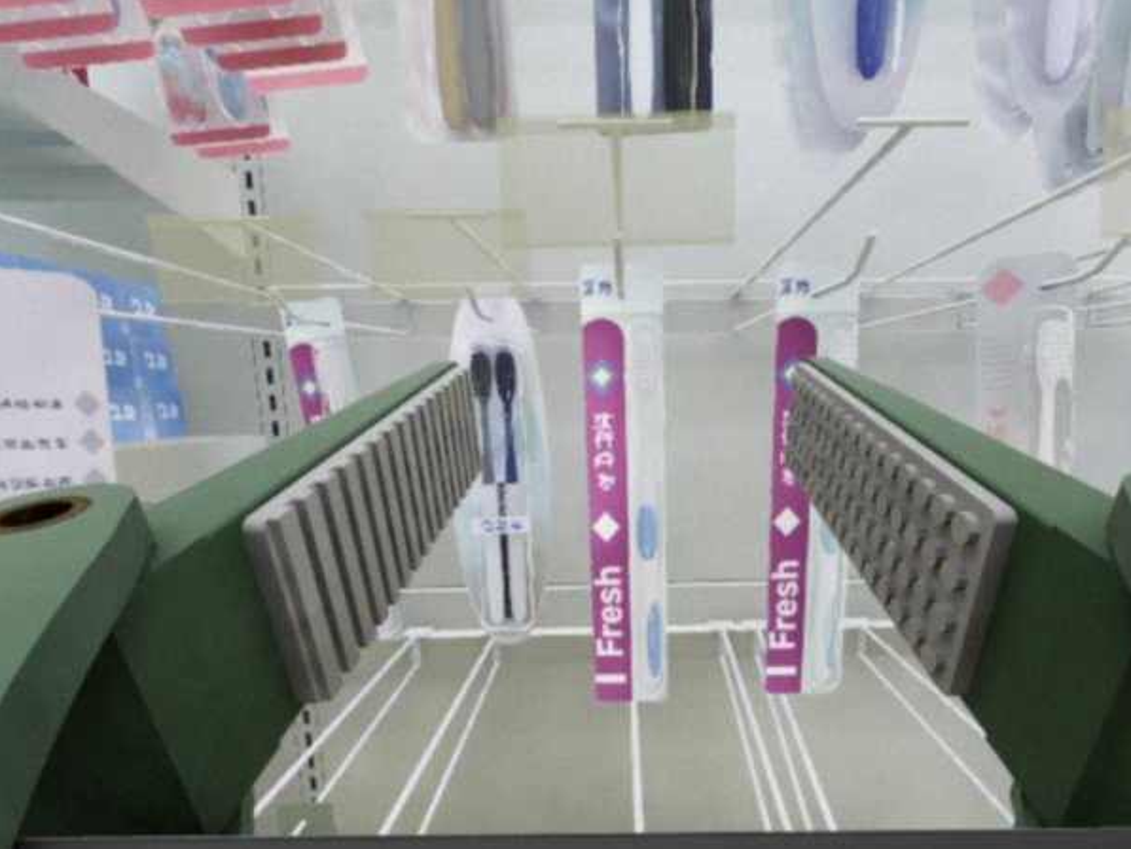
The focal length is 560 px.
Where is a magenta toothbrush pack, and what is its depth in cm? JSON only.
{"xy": [622, 444], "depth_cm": 30.0}
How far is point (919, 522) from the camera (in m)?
0.063
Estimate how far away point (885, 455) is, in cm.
6.9
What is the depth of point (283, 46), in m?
0.311
